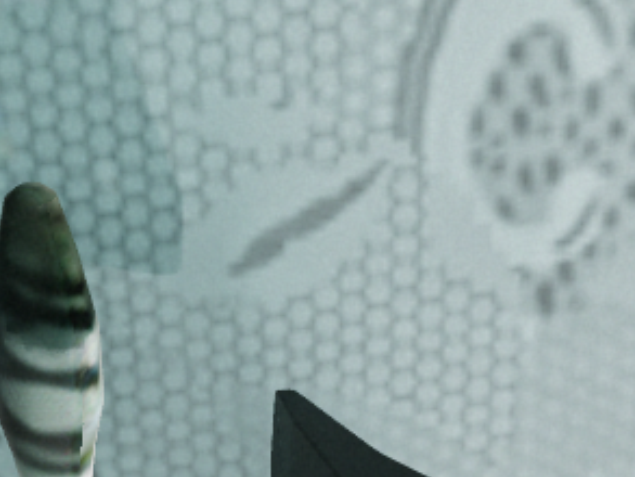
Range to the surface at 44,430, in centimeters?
Around 19 cm.
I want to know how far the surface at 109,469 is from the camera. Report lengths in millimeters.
I'd say 217 mm.
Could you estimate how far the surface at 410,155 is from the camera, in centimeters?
The camera is 20 cm from the surface at 410,155.
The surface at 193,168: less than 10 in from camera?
Yes.
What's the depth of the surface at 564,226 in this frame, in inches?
I'd estimate 8 in.
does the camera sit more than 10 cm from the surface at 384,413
Yes.
